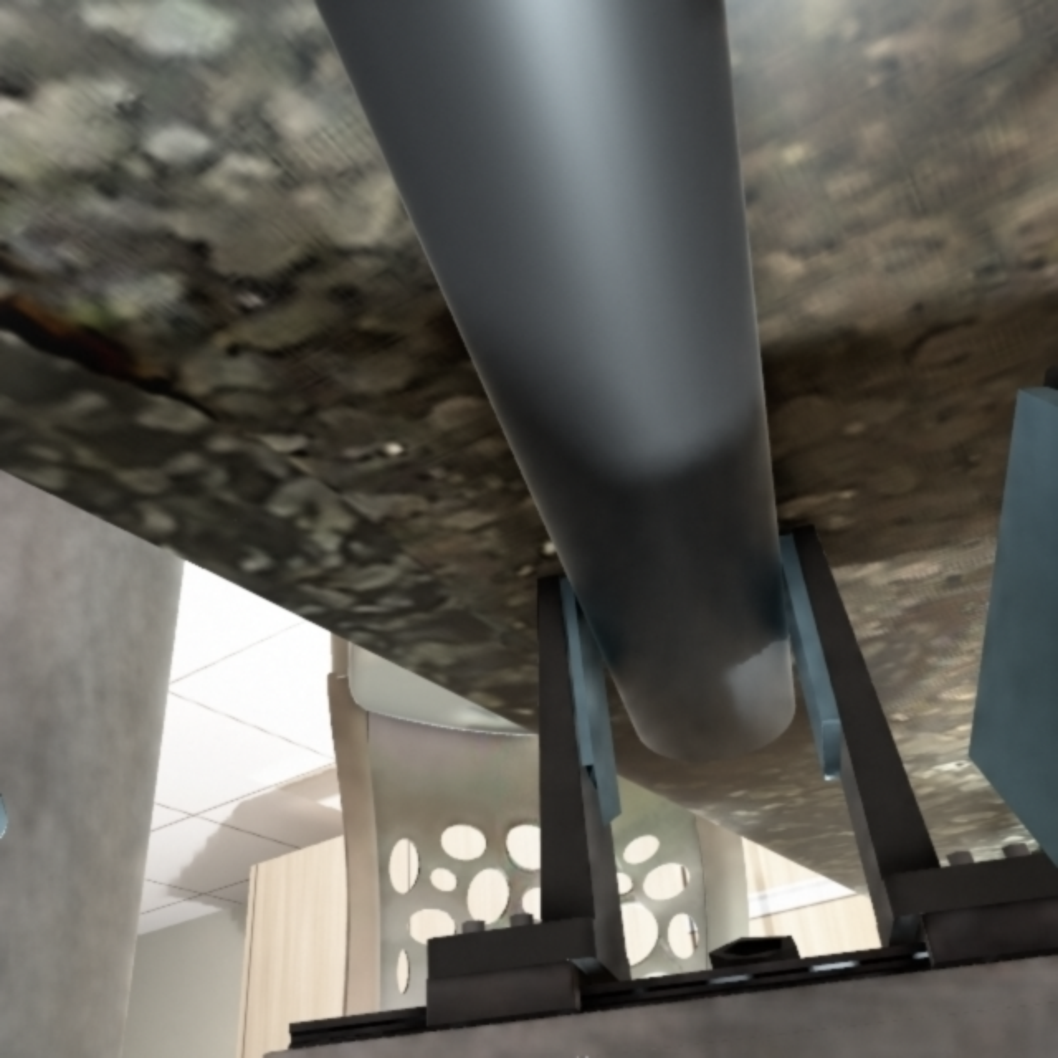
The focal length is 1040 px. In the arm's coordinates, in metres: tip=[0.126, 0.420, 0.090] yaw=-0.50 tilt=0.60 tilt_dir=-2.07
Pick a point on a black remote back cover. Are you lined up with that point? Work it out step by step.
Black remote back cover: at (622, 257)
Where the gripper would land if lowered vertically: (454, 114)
Offset right in the picture ~ 0.018 m
Offset up in the picture ~ -0.018 m
Picture right, in the arm's axes = (cos(yaw), sin(yaw)) = (cos(-0.50), sin(-0.50)) = (0.878, -0.479)
Picture up, in the arm's axes = (-sin(yaw), cos(yaw)) = (0.479, 0.878)
Move = offset right * picture right + offset up * picture up = 0.018 * (0.878, -0.479) + (-0.018) * (0.479, 0.878) = (0.007, -0.024) m
Target = tip + move = (0.126, 0.420) + (0.007, -0.024) = (0.133, 0.396) m
Length of the move = sqrt(0.007**2 + (-0.024)**2) = 0.025 m
Lined up (within 0.02 m)? 0.025 >= 0.02, so no
